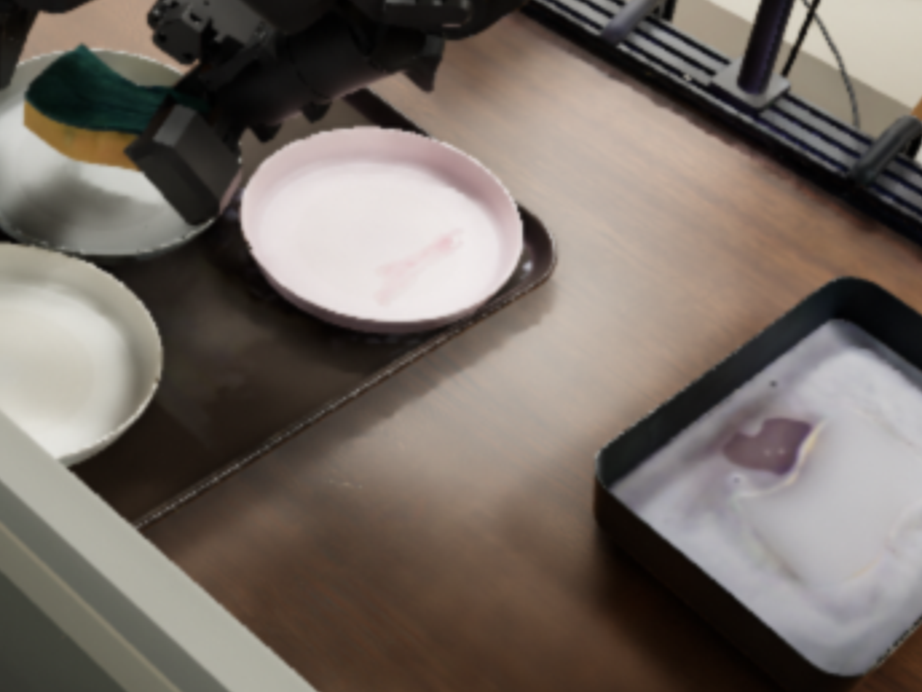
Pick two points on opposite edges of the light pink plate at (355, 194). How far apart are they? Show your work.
Real size ≈ 18.5 cm
Edge pixels: (241, 230), (522, 230)
Size in the image = 522 - 241 = 281 px
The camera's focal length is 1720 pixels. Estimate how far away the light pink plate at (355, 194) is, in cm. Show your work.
Distance from the camera = focal length * real size / size in the image = 1720 * 18.5 / 281 = 113.2 cm
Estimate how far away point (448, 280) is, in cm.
111.1
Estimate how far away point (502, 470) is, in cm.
100.3
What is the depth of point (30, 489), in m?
0.514
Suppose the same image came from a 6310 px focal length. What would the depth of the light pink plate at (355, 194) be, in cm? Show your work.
Distance from the camera = focal length * real size / size in the image = 6310 * 18.5 / 281 = 415.4 cm
